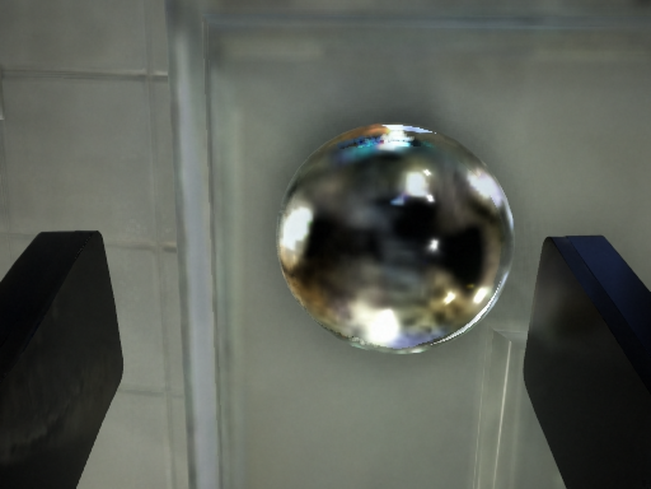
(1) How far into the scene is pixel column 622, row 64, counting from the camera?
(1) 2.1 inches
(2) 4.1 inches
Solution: 2
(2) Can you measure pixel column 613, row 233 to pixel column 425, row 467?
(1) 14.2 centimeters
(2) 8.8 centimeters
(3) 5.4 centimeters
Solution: 3
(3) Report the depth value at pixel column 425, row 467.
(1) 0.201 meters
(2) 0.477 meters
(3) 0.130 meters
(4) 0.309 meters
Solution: 3
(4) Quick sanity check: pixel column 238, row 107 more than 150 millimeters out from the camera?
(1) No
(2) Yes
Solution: 1
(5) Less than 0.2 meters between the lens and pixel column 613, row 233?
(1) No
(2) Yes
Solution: 2
